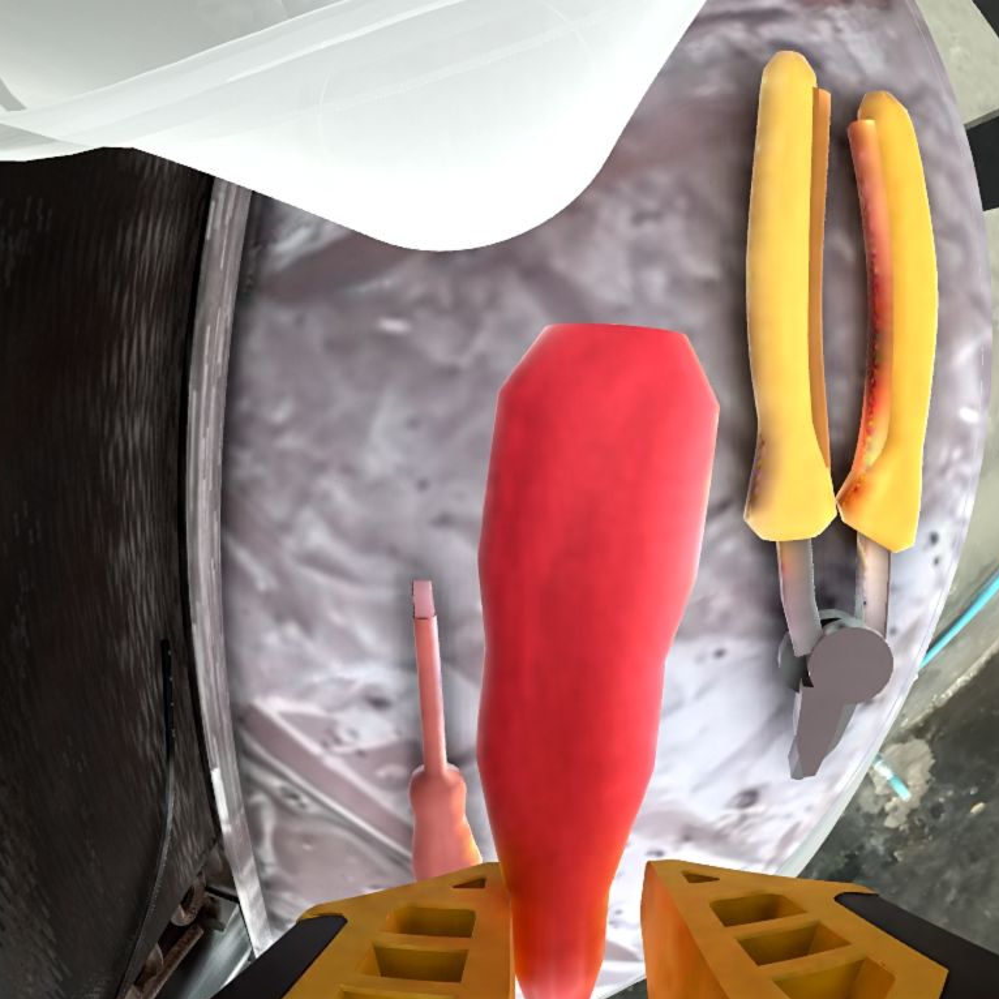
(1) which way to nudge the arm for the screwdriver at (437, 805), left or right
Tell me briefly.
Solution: Left for the screwdriver at (437, 805).
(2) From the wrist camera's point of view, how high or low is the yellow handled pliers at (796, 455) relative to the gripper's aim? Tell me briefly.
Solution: Move 7.4 centimeters up.
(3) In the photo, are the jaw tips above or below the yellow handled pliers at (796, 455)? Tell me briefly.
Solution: In the photo, the jaw tips are below the yellow handled pliers at (796, 455).
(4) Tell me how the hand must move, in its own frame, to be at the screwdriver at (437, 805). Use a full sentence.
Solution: Move the gripper 3.7 centimeters left, 3.4 centimeters down and 7.9 centimeters forward.
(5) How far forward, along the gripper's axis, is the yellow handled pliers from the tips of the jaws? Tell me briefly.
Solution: It's 5.8 centimeters.
